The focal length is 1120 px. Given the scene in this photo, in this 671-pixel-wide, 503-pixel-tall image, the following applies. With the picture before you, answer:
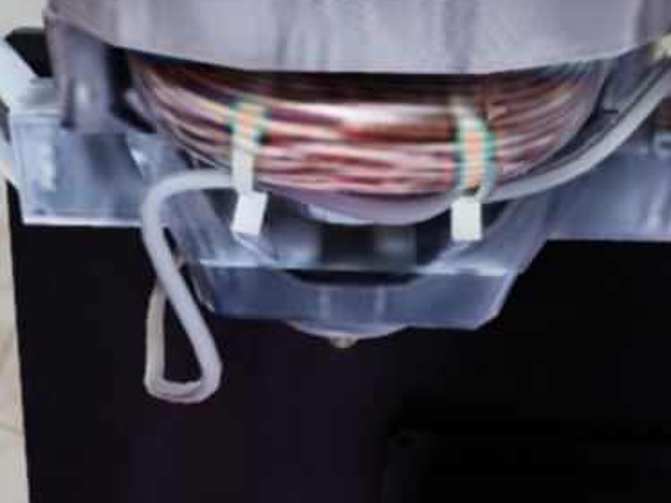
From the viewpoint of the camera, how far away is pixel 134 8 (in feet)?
0.43

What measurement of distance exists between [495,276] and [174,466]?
0.48m

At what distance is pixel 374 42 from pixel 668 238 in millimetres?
73

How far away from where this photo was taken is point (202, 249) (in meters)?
0.16

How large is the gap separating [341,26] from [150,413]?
19.58 inches

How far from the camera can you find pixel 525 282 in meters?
0.56

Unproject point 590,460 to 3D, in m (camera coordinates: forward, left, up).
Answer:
(0.591, -0.132, -0.109)

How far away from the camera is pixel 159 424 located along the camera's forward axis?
600mm

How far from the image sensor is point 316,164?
135mm

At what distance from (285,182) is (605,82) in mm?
46

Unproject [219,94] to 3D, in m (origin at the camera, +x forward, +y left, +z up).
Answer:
(0.137, 0.014, 0.019)

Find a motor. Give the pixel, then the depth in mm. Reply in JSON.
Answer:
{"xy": [426, 29], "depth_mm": 123}

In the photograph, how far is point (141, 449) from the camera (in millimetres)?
608

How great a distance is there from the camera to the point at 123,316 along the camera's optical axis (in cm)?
57.1

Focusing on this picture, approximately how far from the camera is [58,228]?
1.801 ft
